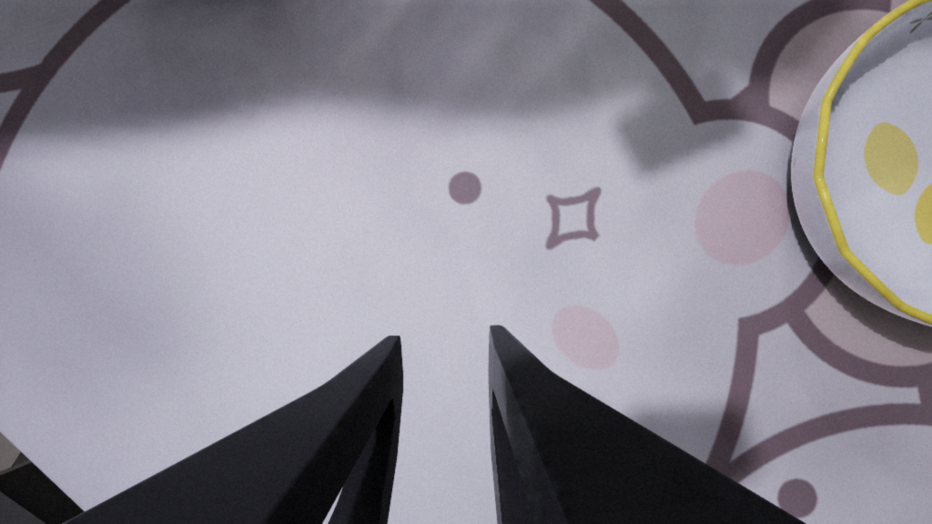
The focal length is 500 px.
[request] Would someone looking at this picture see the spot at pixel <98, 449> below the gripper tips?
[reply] Yes.
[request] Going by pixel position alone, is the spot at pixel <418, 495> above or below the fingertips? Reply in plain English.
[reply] The spot at pixel <418, 495> appears below the fingertips in the picture.
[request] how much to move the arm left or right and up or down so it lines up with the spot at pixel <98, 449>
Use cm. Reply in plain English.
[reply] Move the gripper 17.9 cm left and 12.7 cm down.
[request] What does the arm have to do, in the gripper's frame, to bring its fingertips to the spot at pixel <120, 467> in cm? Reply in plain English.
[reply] The spot at pixel <120, 467> is 16.7 cm left, 13.4 cm down and 8.5 cm forward.
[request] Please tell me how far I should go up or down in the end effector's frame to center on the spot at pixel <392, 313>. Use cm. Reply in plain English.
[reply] For the arm to point straight at the spot at pixel <392, 313>, its up/down shift in gripper coordinates is 6.4 cm down.
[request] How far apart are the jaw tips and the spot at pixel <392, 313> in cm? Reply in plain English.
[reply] roughly 13.7 cm
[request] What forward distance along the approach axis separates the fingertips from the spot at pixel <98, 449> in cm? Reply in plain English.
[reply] Approximately 8.9 cm.
